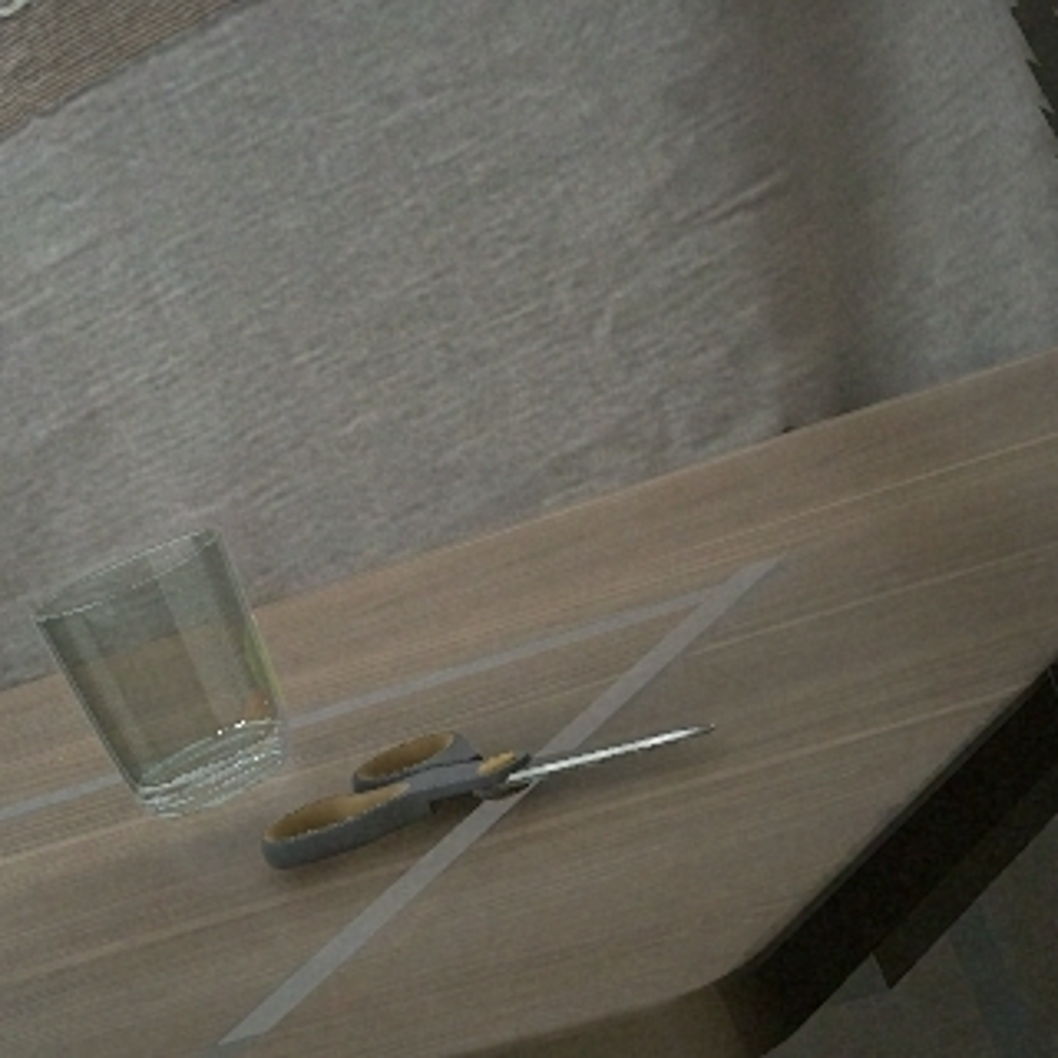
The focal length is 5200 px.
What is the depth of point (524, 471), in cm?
224.0
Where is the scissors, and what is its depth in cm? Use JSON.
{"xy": [381, 808], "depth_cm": 173.4}
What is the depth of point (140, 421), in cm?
232.9
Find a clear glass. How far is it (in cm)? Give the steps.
Location: (170, 603)
Edges: (89, 722), (260, 636)
Apparent size = √((260 − 89)² + (722 − 636)²) = 191 px
True size ≈ 7.1 cm
Distance from the camera = focal length × true size / apparent size = 5200 × 7.1 / 191 = 193.3 cm
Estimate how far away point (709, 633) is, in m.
1.837
